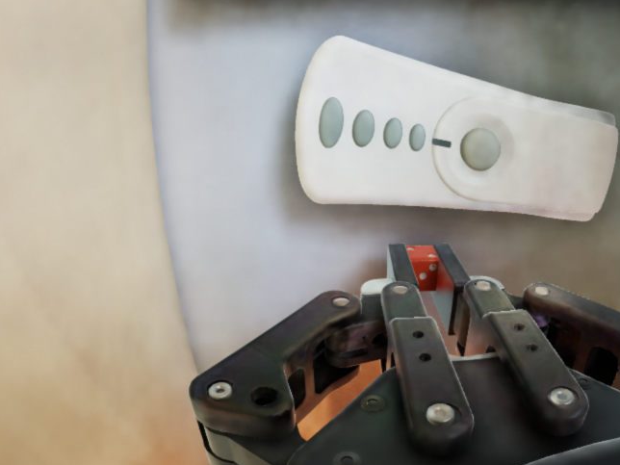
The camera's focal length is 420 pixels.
range to the white remote control located at (387, 134) = 13.3 centimetres
viewer distance to the spot at pixel (192, 156) = 17.8 centimetres
measured depth of the spot at pixel (555, 78) = 14.9 centimetres
measured depth of the spot at pixel (258, 58) = 16.0 centimetres
farther from lens, the spot at pixel (177, 157) or the spot at pixel (442, 296) = the spot at pixel (177, 157)
3D dist the spot at pixel (258, 58) to the white remote control located at (387, 134) = 6.8 centimetres
the spot at pixel (404, 131) depth value = 13.2 centimetres
